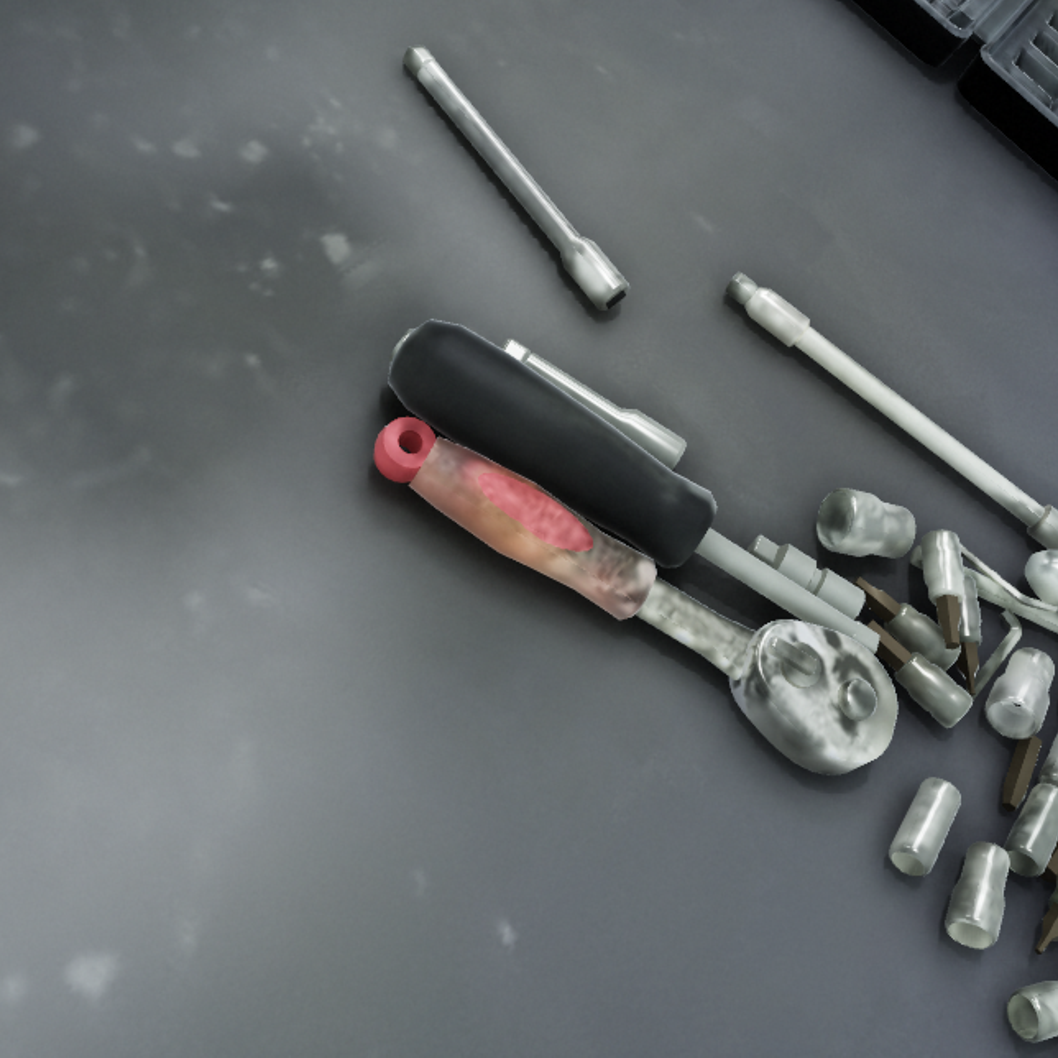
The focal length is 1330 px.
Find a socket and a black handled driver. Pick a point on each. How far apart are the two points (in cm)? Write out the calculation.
Socket: pixel (1047, 818), depth ≈ 34.6 cm
Black handled driver: pixel (475, 396), depth ≈ 31.7 cm
Offset across the image ≈ 18.0 cm
Depth offset = 34.6 − 31.7 = 2.9 cm
Straight-line distance = √(offset across the image² + depth offset²) = √(18.0² + 2.9²) = 18.2 cm
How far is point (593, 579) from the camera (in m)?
0.320
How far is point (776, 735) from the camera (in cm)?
32.7
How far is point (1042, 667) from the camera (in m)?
0.368
